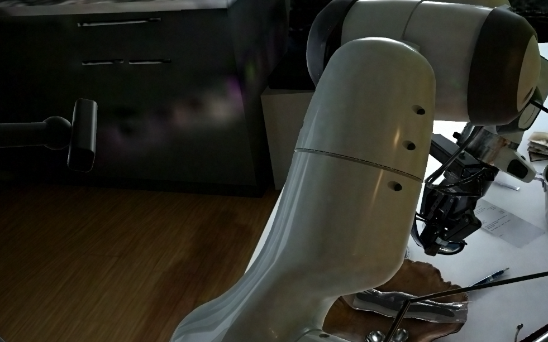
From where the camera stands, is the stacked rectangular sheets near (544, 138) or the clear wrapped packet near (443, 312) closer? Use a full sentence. In the comparison between the stacked rectangular sheets near (544, 138) and the clear wrapped packet near (443, 312), the closer to the camera is the clear wrapped packet.
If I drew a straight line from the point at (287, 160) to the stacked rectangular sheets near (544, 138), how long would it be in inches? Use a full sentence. As the crow flies, the point at (287, 160) to the stacked rectangular sheets near (544, 138) is 55.6 inches.
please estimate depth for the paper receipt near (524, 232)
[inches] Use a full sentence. The distance between the camera and the paper receipt near (524, 232) comes out to 52.5 inches.
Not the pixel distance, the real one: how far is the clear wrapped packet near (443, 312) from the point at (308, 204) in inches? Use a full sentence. The distance from the clear wrapped packet near (443, 312) to the point at (308, 204) is 26.4 inches.
